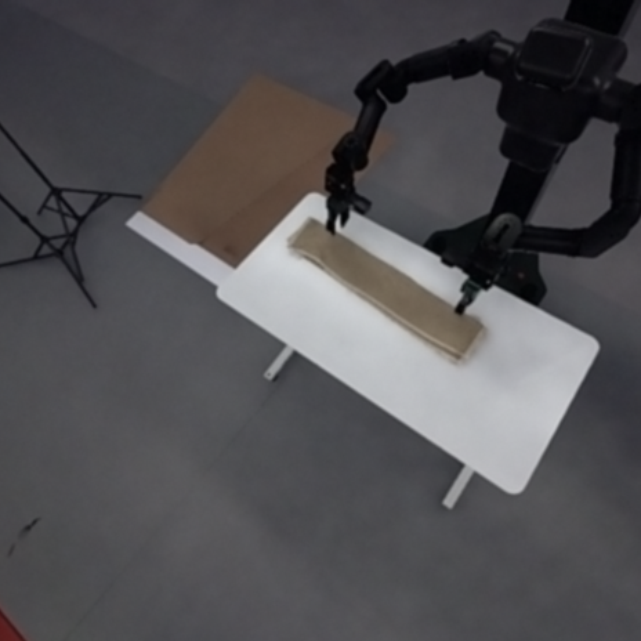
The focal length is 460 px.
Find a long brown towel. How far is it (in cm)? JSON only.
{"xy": [375, 286], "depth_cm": 161.0}
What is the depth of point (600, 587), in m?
1.853
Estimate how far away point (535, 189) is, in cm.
172.1
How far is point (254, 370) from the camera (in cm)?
236.5
